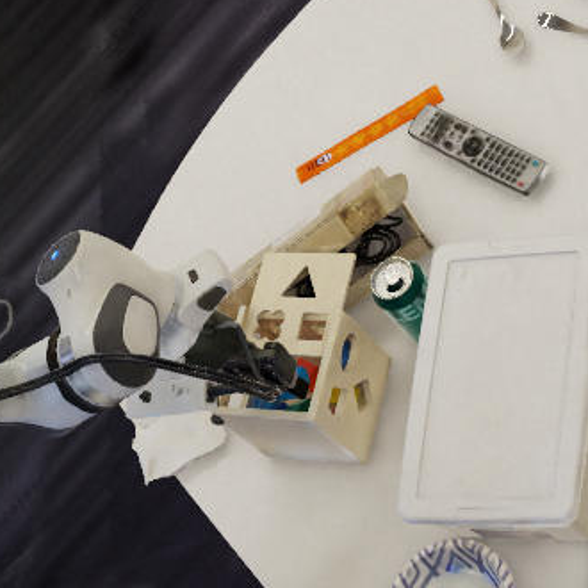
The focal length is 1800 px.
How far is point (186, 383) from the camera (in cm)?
189.6
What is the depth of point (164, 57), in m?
3.67
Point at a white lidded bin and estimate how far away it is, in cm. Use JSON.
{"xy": [544, 531], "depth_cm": 191.0}
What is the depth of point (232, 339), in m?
1.96
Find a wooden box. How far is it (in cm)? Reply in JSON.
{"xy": [257, 321], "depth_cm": 211.8}
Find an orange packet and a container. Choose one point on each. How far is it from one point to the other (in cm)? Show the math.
Orange packet: at (339, 154), depth ≈ 234.5 cm
Container: at (510, 380), depth ≈ 193.4 cm
Gap across the image ≈ 32.1 cm
Depth gap = 234.5 − 193.4 = 41.1 cm
Distance = √(gap across the image² + depth gap²) = √(32.1² + 41.1²) = 52.1 cm
